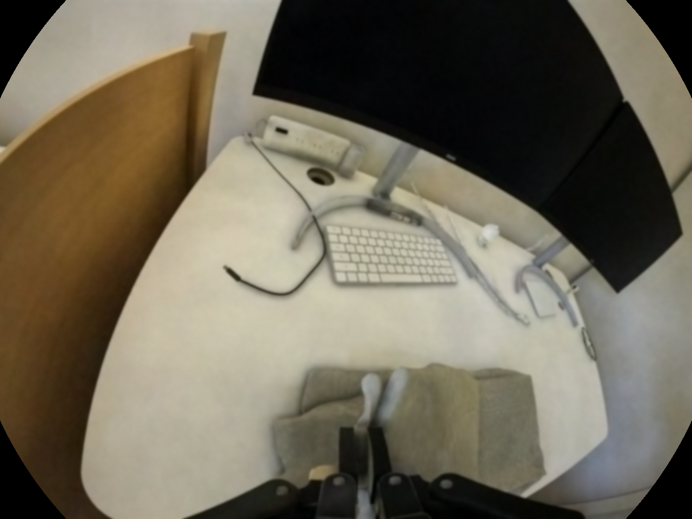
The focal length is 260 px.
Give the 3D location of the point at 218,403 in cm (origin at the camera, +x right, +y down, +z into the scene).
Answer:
(-14.2, 16.0, 24.0)

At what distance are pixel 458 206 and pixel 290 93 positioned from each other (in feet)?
1.982

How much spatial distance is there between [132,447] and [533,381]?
0.715m

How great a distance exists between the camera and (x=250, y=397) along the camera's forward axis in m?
0.259

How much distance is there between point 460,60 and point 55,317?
59.6 centimetres

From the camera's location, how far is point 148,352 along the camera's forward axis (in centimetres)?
23.4

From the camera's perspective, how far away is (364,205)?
1.791 ft

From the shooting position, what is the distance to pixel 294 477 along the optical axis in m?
0.200

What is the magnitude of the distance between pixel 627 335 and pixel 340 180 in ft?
4.285

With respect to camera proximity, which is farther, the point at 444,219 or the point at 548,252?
the point at 548,252

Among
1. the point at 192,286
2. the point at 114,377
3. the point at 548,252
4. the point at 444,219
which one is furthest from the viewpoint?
the point at 548,252

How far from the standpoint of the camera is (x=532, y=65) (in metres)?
0.242

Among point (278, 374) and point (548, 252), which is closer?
point (278, 374)

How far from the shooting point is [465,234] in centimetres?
65.6

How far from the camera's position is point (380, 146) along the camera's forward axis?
596 mm

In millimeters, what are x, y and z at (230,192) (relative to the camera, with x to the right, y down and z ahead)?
(-204, -119, 424)

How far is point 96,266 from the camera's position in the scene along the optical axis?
0.252 metres

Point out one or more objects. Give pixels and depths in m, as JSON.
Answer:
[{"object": "white flat trackpad", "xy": [538, 297], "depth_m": 0.637}, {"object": "white power strip", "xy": [321, 142], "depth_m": 0.525}, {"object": "monitor", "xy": [455, 80], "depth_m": 0.275}, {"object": "white keyboard", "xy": [416, 266], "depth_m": 0.485}, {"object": "black cable", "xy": [321, 260], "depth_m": 0.404}]
